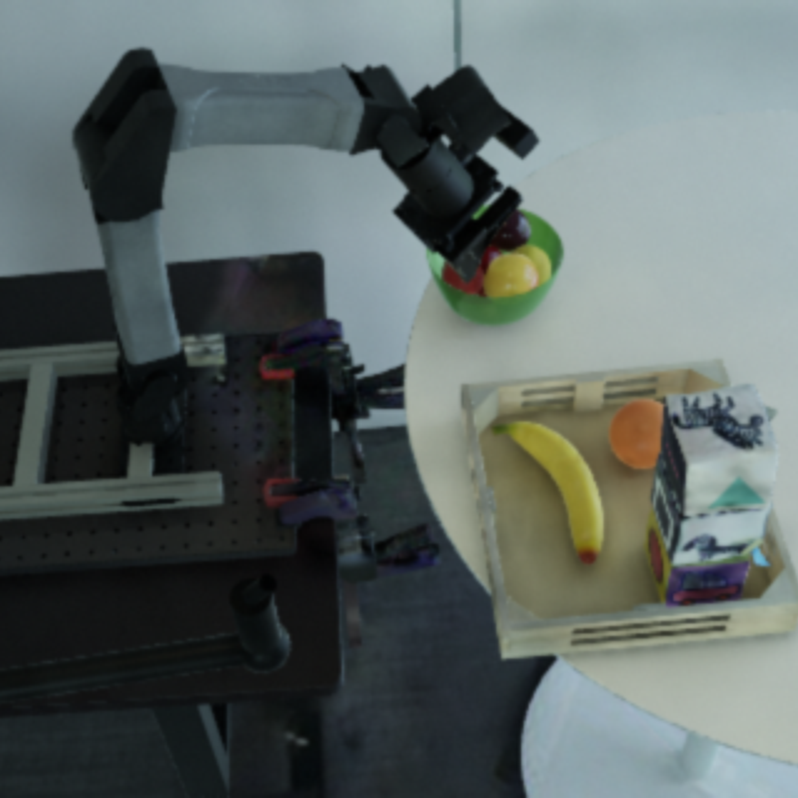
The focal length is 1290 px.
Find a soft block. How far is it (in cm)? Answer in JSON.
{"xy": [729, 475], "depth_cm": 107.7}
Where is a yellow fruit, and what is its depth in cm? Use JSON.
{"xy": [502, 280], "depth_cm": 141.2}
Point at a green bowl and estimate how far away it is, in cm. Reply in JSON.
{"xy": [495, 310], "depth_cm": 143.6}
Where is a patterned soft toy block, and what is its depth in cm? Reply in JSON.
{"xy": [687, 539], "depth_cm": 114.6}
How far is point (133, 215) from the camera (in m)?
1.146
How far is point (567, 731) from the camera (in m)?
2.292
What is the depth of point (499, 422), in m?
1.408
